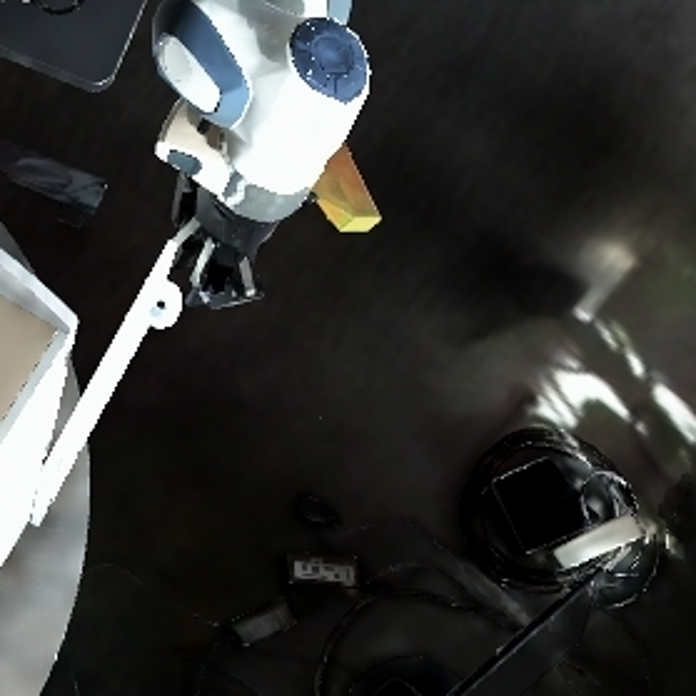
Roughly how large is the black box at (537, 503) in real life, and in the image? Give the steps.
Physical size ≈ 12.3 cm
Edge pixels: (501, 520), (576, 487)
Size in the image = √((576 - 501)² + (520 - 487)²) = 82 px
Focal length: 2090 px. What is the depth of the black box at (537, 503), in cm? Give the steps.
Distance from the camera = focal length · physical size / size in the image = 2090 · 12.3 / 82 = 313.5 cm
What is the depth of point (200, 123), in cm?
171.3
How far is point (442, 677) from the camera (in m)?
3.012
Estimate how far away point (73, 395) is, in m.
2.296
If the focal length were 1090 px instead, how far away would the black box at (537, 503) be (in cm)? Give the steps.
Distance from the camera = focal length · physical size / size in the image = 1090 · 12.3 / 82 = 163.5 cm
